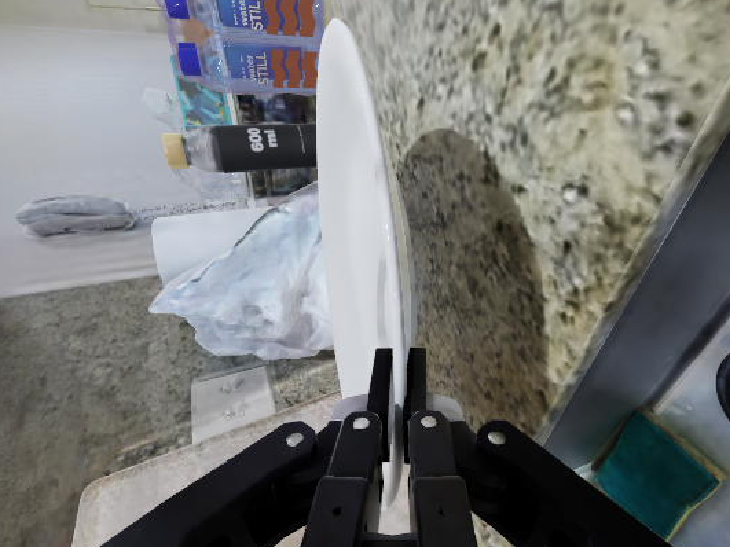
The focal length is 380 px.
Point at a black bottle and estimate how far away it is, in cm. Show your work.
Position in the image: (231, 157)
Edges: (238, 125), (239, 171)
Span in the image = sqrt((239 - 238)**2 + (171 - 125)**2) = 46 px
Real span ~ 6.6 cm
Distance = focal length * real span / span in the image = 380 * 6.6 / 46 = 54.5 cm
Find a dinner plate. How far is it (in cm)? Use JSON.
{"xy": [381, 308], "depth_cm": 22.1}
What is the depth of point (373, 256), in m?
0.229
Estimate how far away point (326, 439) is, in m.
0.112
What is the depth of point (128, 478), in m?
0.446
